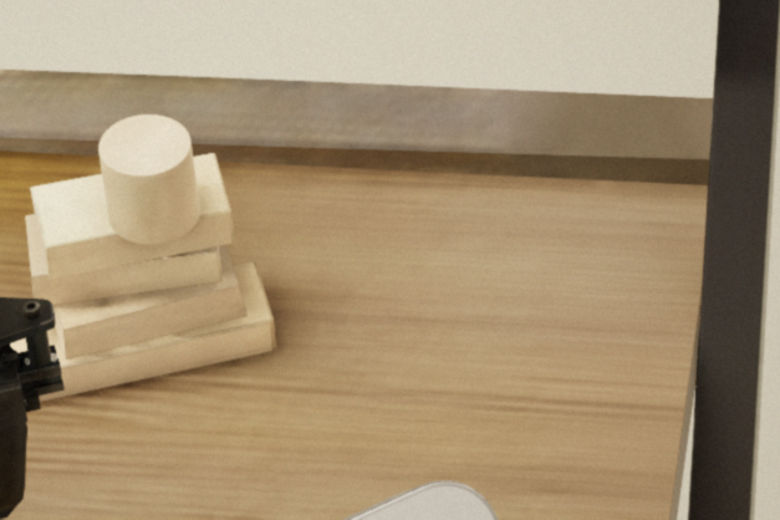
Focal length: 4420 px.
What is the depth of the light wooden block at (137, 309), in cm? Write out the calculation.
True size ≈ 6.1 cm
Opposite edges: (57, 334), (237, 280)
Apparent size = √((237 - 57)² + (334 - 280)²) = 188 px
Depth = focal length · true size / apparent size = 4420 · 6.1 / 188 = 143.4 cm
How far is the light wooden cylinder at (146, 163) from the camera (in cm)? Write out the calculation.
True size ≈ 4.1 cm
Opposite edges: (140, 115), (158, 243)
Apparent size = √((158 - 140)² + (243 - 115)²) = 129 px
Depth = focal length · true size / apparent size = 4420 · 4.1 / 129 = 140.5 cm
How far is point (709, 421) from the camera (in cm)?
141.8
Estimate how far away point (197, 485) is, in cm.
139.4
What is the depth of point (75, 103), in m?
1.540
